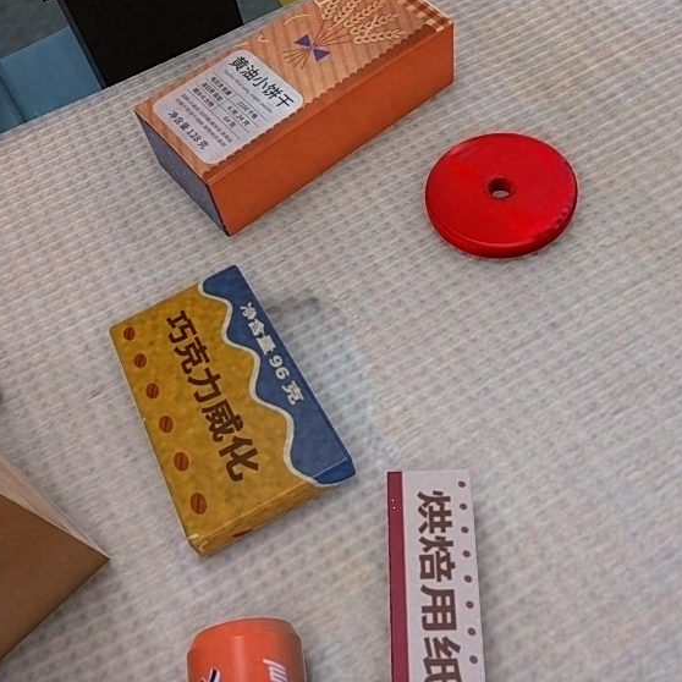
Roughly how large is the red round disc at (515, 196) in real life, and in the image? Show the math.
Real size ≈ 9.4 cm
Edges: (424, 196), (578, 196)
Size in the image = 578 - 424 = 154 px
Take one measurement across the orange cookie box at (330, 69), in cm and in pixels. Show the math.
Real size ≈ 20.4 cm
Edges: (173, 178), (429, 2)
Size in the image = √((429 - 173)² + (178 - 2)²) = 311 px
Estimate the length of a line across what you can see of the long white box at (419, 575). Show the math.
Real size ≈ 4.1 cm
Edges: (388, 577), (477, 574)
Size in the image = √((477 - 388)² + (577 - 574)²) = 89 px
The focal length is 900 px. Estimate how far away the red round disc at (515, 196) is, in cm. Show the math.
Distance from the camera = focal length × real size / size in the image = 900 × 9.4 / 154 = 54.9 cm
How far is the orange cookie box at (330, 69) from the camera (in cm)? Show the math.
Distance from the camera = focal length × real size / size in the image = 900 × 20.4 / 311 = 59.0 cm
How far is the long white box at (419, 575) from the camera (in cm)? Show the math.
Distance from the camera = focal length × real size / size in the image = 900 × 4.1 / 89 = 41.5 cm
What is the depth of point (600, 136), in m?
0.590
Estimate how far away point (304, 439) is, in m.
0.482
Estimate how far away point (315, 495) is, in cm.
48.4
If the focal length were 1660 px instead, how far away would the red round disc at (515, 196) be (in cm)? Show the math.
Distance from the camera = focal length × real size / size in the image = 1660 × 9.4 / 154 = 101.3 cm
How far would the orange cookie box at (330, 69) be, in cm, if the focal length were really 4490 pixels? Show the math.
Distance from the camera = focal length × real size / size in the image = 4490 × 20.4 / 311 = 294.5 cm
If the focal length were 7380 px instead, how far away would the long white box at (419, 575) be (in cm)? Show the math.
Distance from the camera = focal length × real size / size in the image = 7380 × 4.1 / 89 = 340.0 cm
